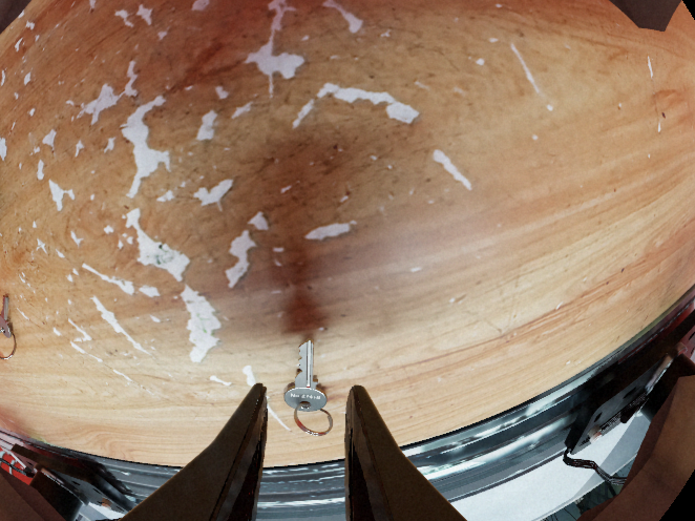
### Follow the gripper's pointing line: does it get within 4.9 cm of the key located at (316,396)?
Yes

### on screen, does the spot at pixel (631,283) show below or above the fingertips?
Above

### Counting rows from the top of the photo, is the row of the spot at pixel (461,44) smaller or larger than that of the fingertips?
Smaller

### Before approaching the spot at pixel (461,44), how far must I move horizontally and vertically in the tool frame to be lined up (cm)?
Right: 4.9 cm / up: 11.4 cm

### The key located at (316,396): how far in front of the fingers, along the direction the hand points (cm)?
2.0 cm

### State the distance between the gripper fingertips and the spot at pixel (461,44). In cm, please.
12.9 cm

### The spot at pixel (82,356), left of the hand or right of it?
Left

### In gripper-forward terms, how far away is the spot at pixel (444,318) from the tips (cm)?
2.9 cm

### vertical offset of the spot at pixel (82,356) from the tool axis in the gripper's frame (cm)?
Down: 2.2 cm

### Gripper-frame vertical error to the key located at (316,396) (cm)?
Down: 2.6 cm

